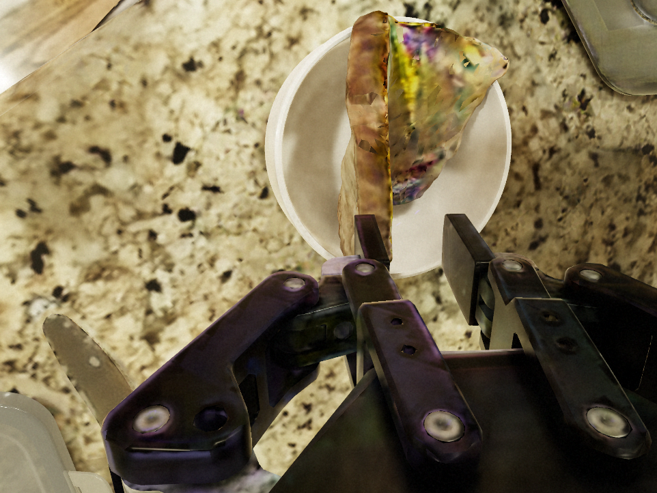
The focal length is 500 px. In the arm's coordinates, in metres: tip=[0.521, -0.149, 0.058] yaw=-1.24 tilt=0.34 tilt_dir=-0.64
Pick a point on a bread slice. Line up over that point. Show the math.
Bread slice: at (407, 151)
Going straight down, the gripper lands at: (388, 228)
Error right in the image ≈ 0.022 m
Error up in the image ≈ 0.027 m
Image right, in the arm's axes = (cos(yaw), sin(yaw)) = (cos(-1.24), sin(-1.24)) = (0.325, -0.946)
Image up, in the arm's axes = (-sin(yaw), cos(yaw)) = (0.946, 0.325)
Move = error right · image right + error up · image up = 0.022 · (0.325, -0.946) + 0.027 · (0.946, 0.325) = (0.033, -0.012) m
New position = tip + move = (0.521, -0.149) + (0.033, -0.012) = (0.554, -0.161) m
Distance to move = √(0.033² + (-0.012)²) = 0.035 m
Lined up before moving (within 0.02 m)? 0.035 ≥ 0.02, so no
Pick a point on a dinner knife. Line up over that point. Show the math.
Dinner knife: at (74, 356)
Going straight down, the gripper lands at: (388, 228)
Error right in the image ≈ -0.127 m
Error up in the image ≈ -0.064 m
Image right, in the arm's axes = (cos(yaw), sin(yaw)) = (cos(-1.24), sin(-1.24)) = (0.325, -0.946)
Image up, in the arm's axes = (-sin(yaw), cos(yaw)) = (0.946, 0.325)
Move = error right · image right + error up · image up = -0.127 · (0.325, -0.946) + (-0.064) · (0.946, 0.325) = (-0.102, 0.099) m
New position = tip + move = (0.521, -0.149) + (-0.102, 0.099) = (0.419, -0.050) m
Distance to move = √((-0.102)² + 0.099²) = 0.142 m
Lined up before moving (within 0.02 m)? 0.142 ≥ 0.02, so no
